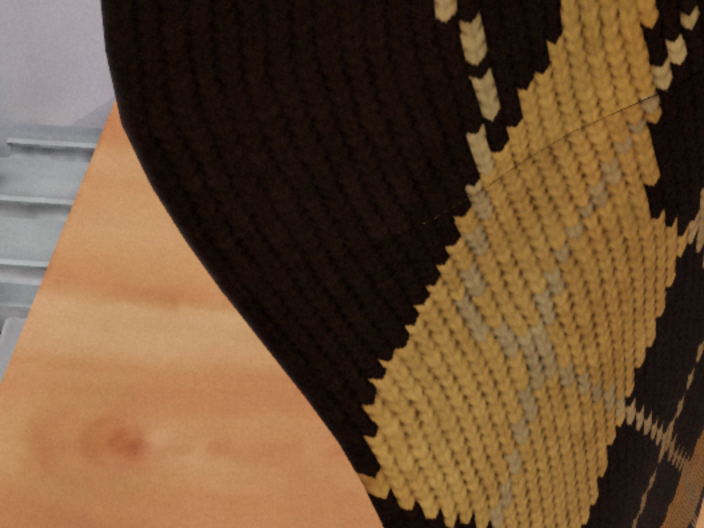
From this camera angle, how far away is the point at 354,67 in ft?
0.358

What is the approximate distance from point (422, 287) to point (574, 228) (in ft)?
0.050

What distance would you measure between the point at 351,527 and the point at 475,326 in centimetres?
23.3

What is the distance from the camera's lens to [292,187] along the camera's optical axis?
0.113 m

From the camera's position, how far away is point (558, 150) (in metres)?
0.123

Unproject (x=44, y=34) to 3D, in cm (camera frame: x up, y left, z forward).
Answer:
(7.2, 9.6, 48.2)

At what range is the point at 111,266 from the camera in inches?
16.59

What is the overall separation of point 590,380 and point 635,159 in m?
0.023

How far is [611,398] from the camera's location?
0.143 meters

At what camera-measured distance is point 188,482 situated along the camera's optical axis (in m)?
0.361

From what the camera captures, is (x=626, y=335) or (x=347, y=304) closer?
(x=347, y=304)

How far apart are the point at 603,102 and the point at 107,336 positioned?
0.291 meters

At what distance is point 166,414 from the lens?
378 millimetres

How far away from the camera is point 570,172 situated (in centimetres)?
12.4

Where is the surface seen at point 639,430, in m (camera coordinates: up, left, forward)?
(-0.016, -0.028, 0.151)

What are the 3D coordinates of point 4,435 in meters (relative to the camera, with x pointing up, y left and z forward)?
(-0.042, 0.084, 0.370)

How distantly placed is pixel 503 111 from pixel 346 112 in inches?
0.51

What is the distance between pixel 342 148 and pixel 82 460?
26.6 cm

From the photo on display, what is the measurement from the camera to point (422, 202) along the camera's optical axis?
4.59 inches
